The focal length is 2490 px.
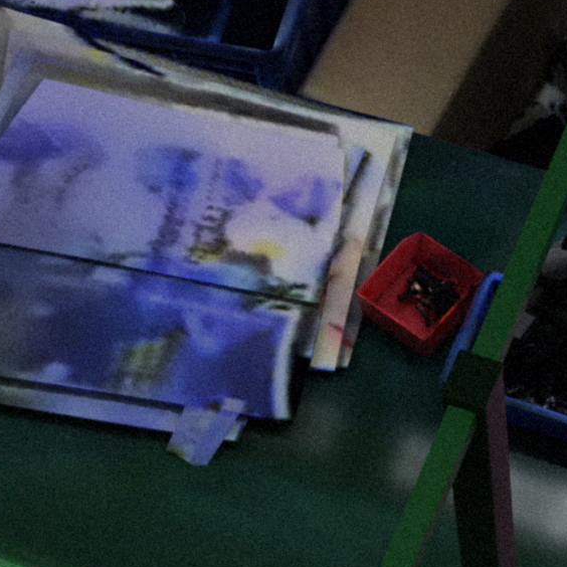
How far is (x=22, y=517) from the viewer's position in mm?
3194

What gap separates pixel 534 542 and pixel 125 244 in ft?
2.243

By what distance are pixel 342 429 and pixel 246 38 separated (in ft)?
2.273

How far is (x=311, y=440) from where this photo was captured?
320.2 centimetres

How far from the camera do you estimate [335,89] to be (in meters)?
3.568

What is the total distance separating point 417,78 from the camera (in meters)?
3.571

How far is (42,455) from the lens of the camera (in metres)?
3.234

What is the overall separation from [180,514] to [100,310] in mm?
308

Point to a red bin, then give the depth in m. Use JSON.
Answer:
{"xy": [377, 301], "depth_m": 3.289}

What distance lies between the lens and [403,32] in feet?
11.833

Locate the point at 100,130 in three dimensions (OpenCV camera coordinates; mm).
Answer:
(-252, -211, 3428)

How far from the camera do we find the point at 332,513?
10.333 feet

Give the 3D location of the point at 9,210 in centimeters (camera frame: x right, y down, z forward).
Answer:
(-37.1, -9.9, 337.9)

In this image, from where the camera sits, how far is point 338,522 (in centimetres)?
314.3

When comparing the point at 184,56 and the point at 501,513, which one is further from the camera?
the point at 184,56

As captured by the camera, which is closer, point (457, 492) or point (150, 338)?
point (457, 492)

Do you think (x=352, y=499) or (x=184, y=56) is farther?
(x=184, y=56)

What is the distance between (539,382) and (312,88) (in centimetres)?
62.5
